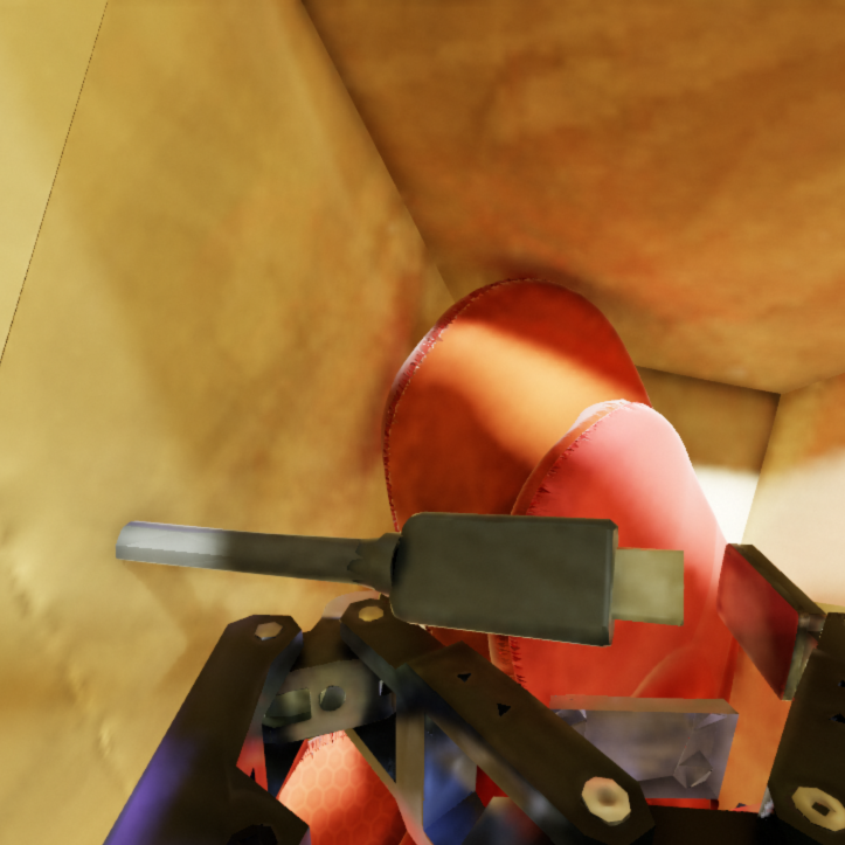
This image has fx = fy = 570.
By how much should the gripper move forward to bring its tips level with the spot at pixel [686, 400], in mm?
About 119 mm.
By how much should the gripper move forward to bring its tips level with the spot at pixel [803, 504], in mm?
About 54 mm.
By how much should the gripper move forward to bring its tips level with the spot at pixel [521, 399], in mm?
About 20 mm.
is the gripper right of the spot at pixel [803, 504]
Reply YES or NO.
NO
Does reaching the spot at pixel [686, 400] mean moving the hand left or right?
Should be right.
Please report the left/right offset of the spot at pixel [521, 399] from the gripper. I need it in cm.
Something like 1.1 cm left.
